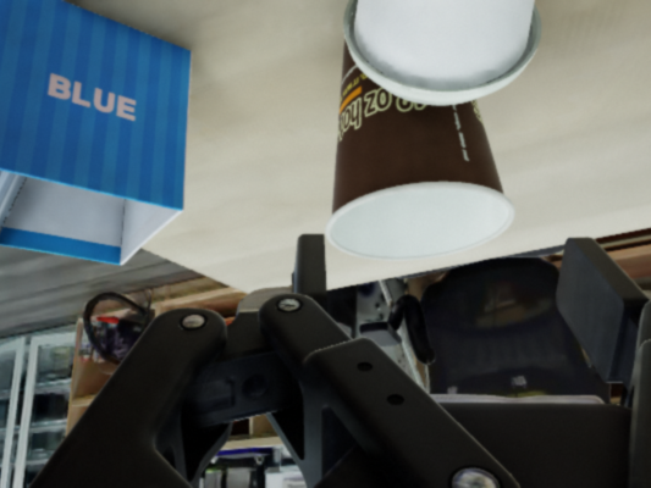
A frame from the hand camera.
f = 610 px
which nearer point (447, 209) vs point (244, 143) = point (447, 209)
Euclidean point (570, 392)–point (447, 209) = 142.3 centimetres
distance from camera to point (357, 22) = 25.0 centimetres
point (570, 392) distance from lens = 156.7 centimetres
